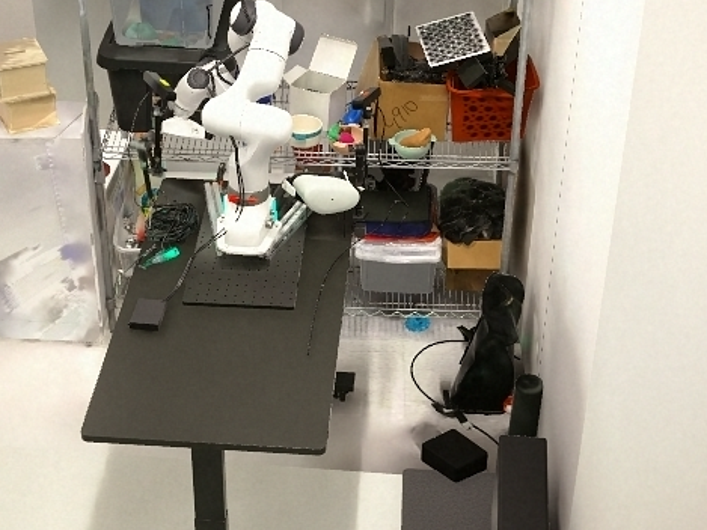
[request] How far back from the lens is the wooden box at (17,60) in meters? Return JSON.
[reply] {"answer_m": 4.63}
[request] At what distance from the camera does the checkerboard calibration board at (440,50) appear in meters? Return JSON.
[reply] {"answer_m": 4.81}
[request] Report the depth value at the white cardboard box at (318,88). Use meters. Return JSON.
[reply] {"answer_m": 5.03}
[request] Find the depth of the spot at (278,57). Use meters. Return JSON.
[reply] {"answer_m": 4.12}
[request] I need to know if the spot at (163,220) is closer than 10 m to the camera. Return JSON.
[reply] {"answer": true}
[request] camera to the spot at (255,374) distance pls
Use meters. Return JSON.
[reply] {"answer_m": 3.85}
